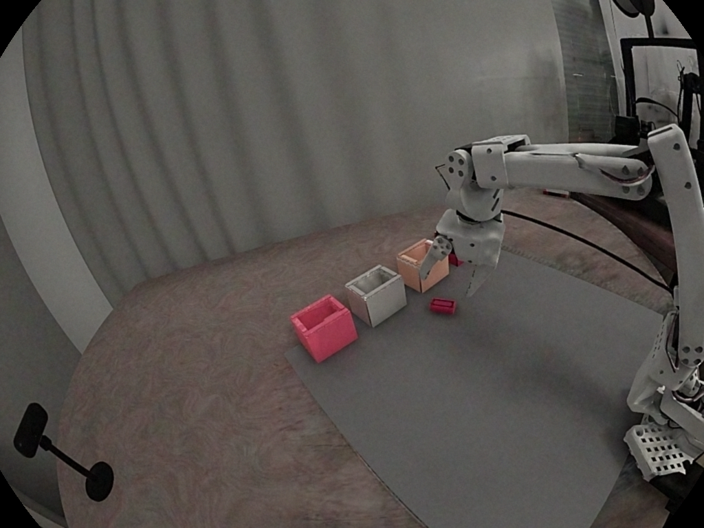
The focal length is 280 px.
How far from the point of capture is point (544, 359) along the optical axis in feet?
0.808

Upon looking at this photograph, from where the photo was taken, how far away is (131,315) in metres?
0.542

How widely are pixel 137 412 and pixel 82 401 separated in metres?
0.194

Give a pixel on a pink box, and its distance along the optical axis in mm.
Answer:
(328, 332), 321 mm

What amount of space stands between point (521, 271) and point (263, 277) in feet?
1.557

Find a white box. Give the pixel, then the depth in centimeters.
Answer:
(364, 297), 34.0 centimeters

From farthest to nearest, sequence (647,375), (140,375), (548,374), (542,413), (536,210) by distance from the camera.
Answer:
(536,210), (140,375), (548,374), (542,413), (647,375)

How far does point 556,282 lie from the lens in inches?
13.26

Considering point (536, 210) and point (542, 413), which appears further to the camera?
point (536, 210)

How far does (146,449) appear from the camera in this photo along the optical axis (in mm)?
236

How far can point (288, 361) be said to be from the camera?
340mm

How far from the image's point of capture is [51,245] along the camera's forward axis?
2.327 feet

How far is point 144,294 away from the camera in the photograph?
627 millimetres

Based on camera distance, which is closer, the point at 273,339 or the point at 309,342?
the point at 309,342

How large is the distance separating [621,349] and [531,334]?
0.413ft

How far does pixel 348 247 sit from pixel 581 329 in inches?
17.73

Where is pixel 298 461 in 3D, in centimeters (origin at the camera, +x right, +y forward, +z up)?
(-5.3, 22.3, -19.2)

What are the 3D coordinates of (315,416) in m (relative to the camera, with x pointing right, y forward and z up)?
(-0.038, 0.267, -0.163)

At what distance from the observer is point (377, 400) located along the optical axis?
0.267m
